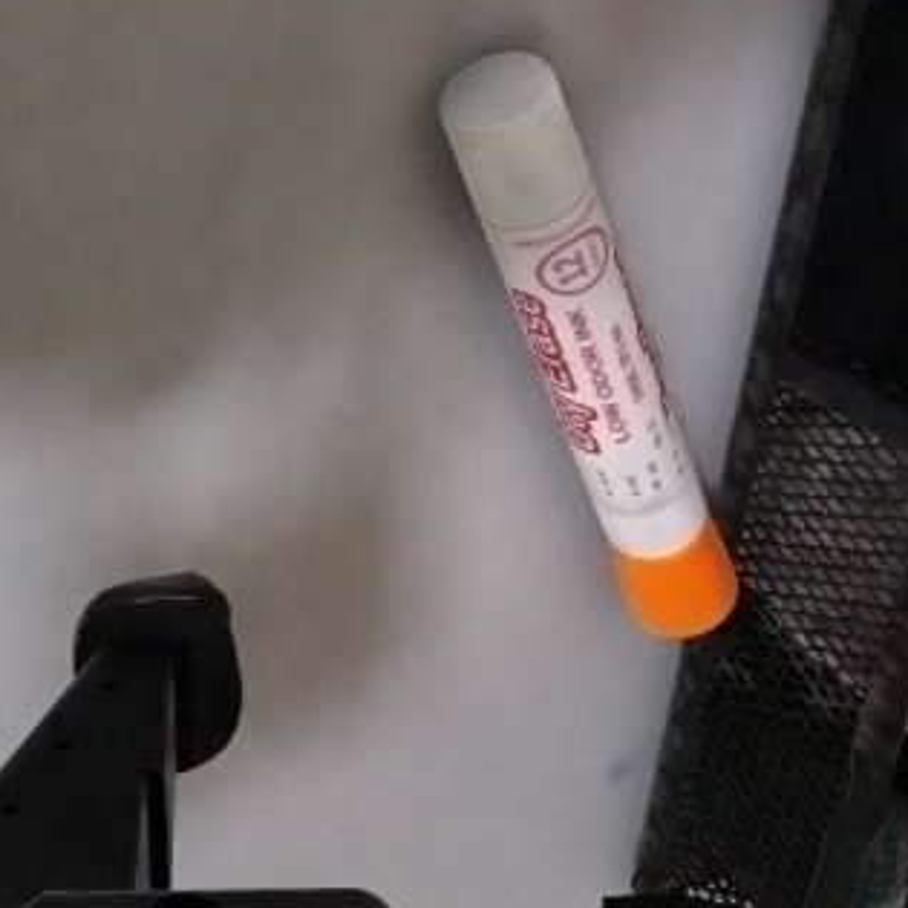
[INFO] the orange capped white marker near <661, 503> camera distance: 27 cm
